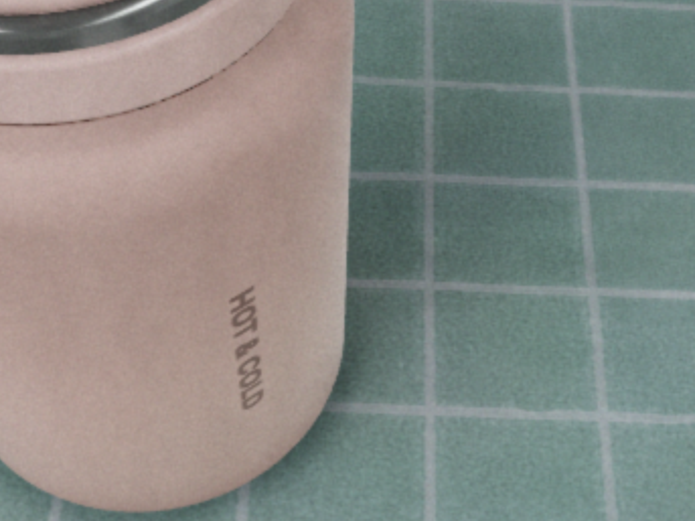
[INFO] the pink flask at (x=53, y=114) camera range: 19 cm
[INFO] depth to the point at (x=33, y=479): 31 cm
[INFO] depth of the point at (x=390, y=402): 33 cm
